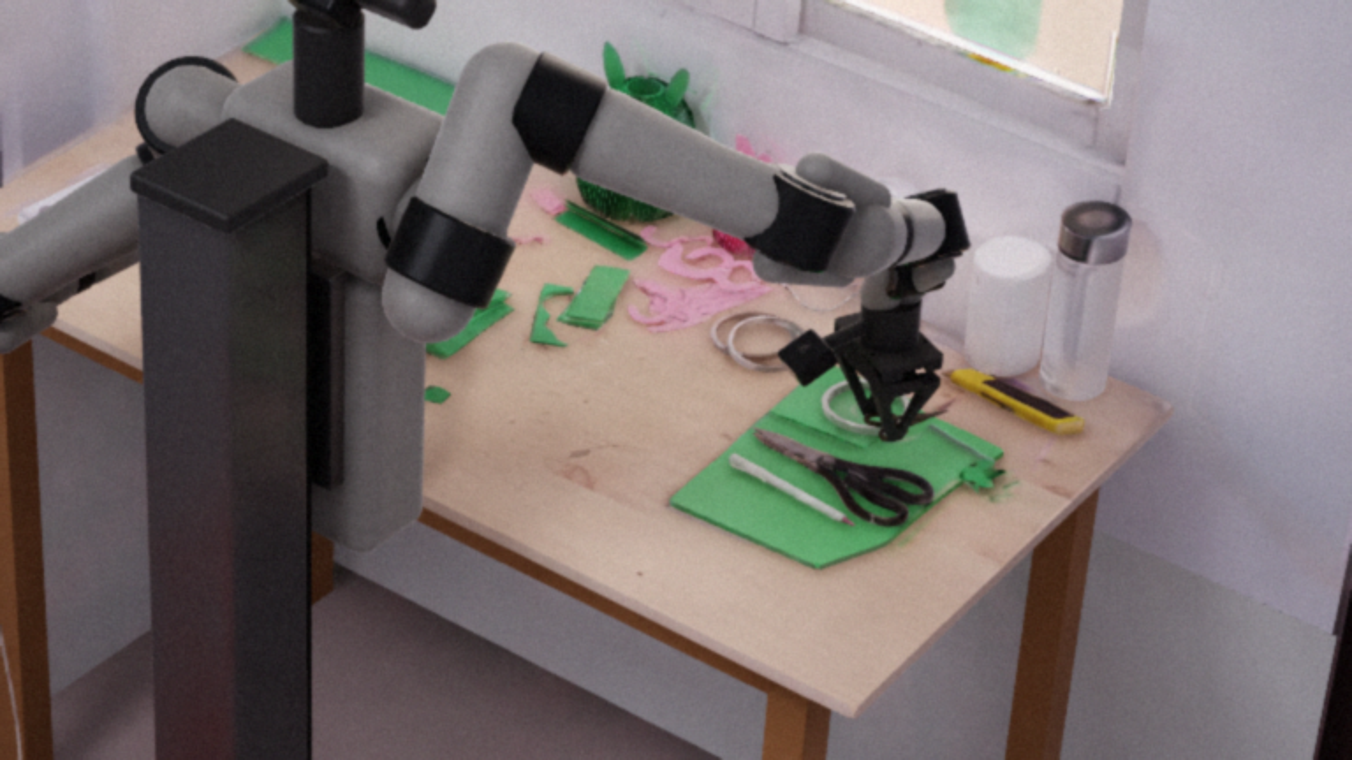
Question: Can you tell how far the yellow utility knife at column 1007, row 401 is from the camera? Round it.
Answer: I'd say 3.6 metres.

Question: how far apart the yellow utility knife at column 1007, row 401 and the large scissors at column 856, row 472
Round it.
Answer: That's roughly 0.2 metres.

